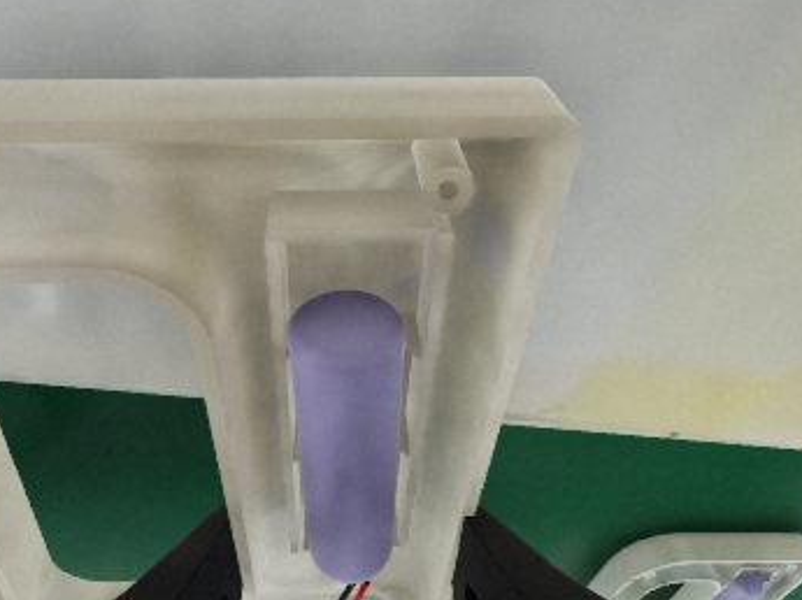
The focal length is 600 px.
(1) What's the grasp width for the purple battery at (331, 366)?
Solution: 1.4 centimeters.
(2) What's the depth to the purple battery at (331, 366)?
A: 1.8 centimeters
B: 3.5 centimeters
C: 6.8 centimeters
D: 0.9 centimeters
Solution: C
